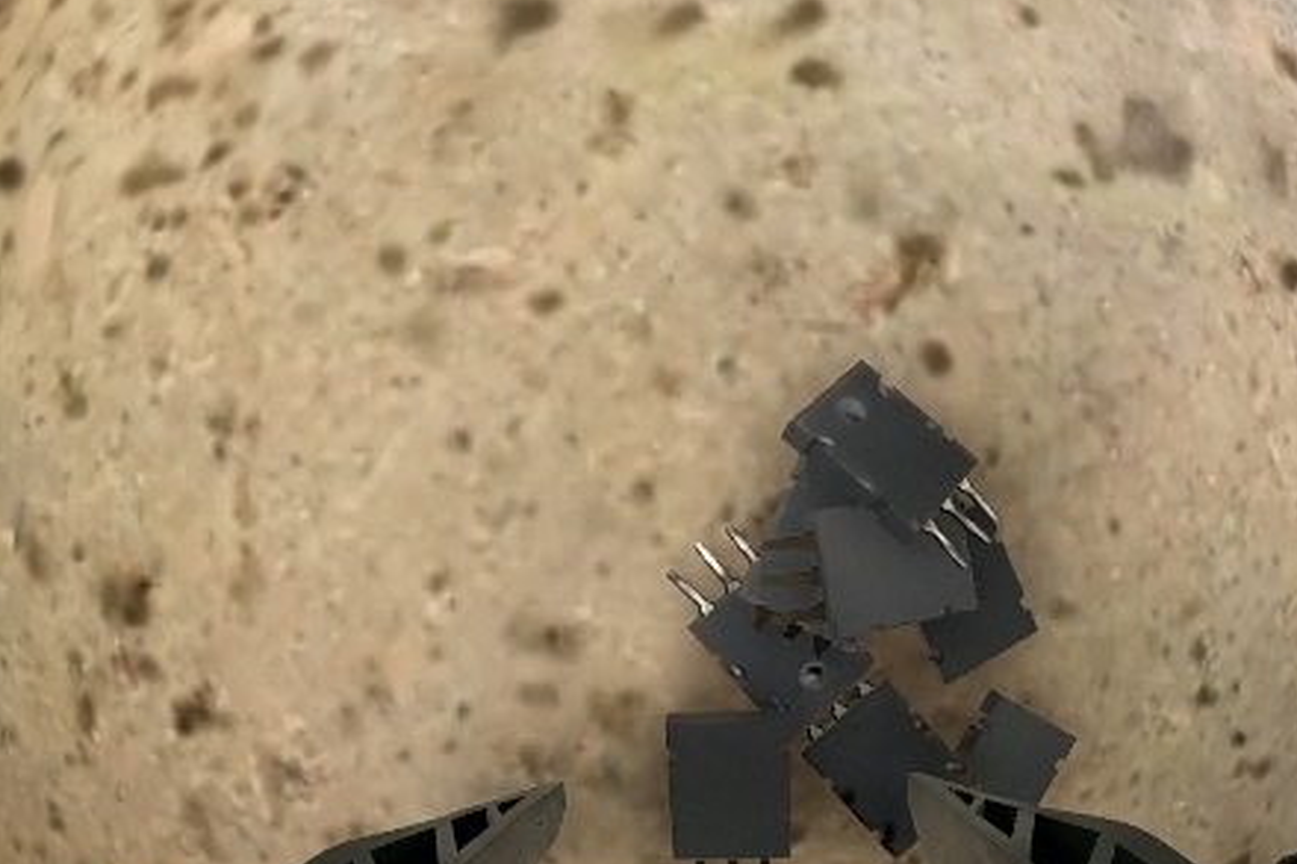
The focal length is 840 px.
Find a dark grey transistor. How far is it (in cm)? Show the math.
Position in the image: (753, 818)
Opposite edges: (669, 806), (789, 806)
Size in the image = 789 − 669 = 120 px
Actual size ≈ 1.9 cm
Depth = focal length × actual size ÷ size in the image = 840 × 1.9 ÷ 120 = 13.3 cm
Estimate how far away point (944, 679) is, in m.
0.136
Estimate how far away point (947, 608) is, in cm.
12.9
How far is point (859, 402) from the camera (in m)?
0.129
